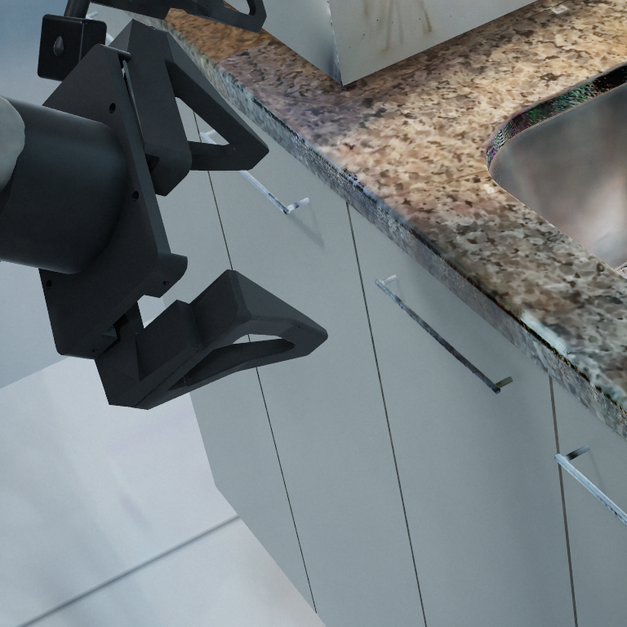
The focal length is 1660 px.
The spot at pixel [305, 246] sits 1521 mm from the camera.
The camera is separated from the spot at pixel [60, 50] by 1066 mm.
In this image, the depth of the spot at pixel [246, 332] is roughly 591 mm.
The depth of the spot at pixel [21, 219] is 563 mm.
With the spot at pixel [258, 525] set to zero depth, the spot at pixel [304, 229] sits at -685 mm.
